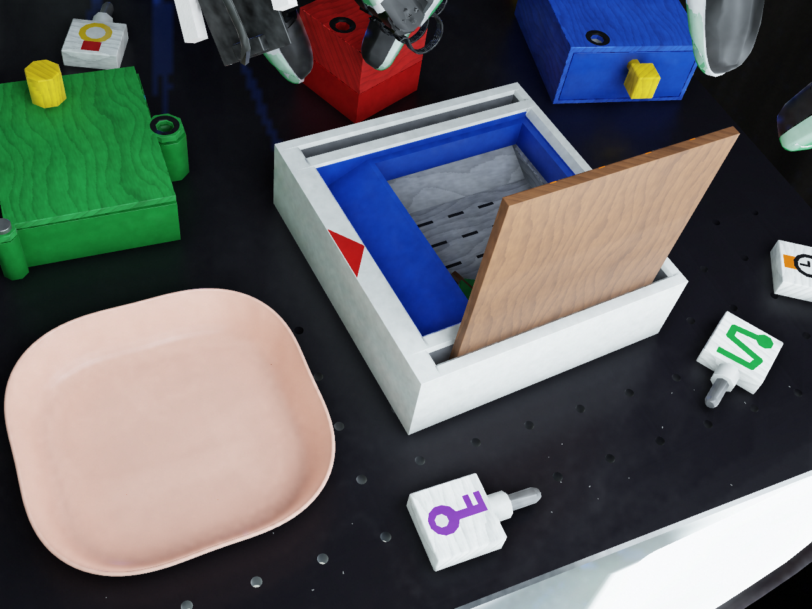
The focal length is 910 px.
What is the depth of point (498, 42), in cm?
64.7
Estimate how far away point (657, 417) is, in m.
0.468
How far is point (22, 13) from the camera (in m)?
0.601
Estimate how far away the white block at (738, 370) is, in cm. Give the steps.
Actual span ≈ 3.4 cm
Edge pixels: (702, 350), (761, 383)
Span in pixels = √((761 - 702)² + (383 - 350)²) = 68 px
Distance from the camera = focal length · actual span / span in pixels = 910 · 3.4 / 68 = 45.5 cm
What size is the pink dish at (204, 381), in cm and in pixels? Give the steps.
Actual span ≈ 13.4 cm
Edge pixels: (17, 477), (313, 378)
Span in pixels = √((313 - 17)² + (477 - 378)²) = 312 px
